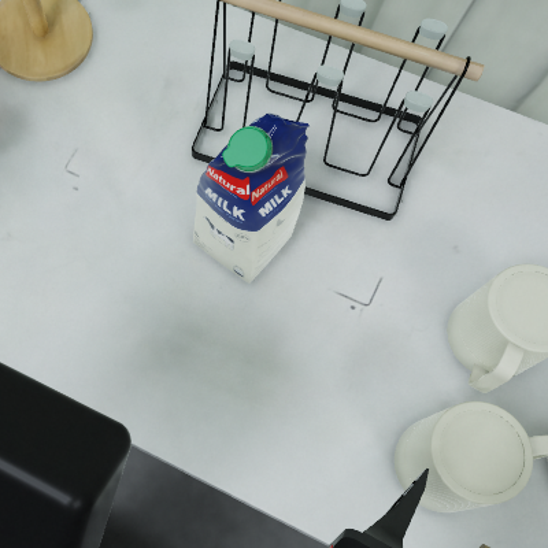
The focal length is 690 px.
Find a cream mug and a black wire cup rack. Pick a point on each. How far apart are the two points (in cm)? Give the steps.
Cream mug: pixel (480, 451), depth ≈ 54.7 cm
Black wire cup rack: pixel (429, 56), depth ≈ 58.5 cm
Gap in the image plane ≈ 32.8 cm
Depth gap = 58.5 - 54.7 = 3.8 cm
Distance = √(gap in the image plane² + depth gap²) = √(32.8² + 3.8²) = 33.0 cm
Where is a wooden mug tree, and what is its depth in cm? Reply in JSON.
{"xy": [32, 36], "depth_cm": 81.2}
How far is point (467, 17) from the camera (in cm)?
70.0
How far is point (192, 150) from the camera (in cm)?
74.7
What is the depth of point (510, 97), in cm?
76.8
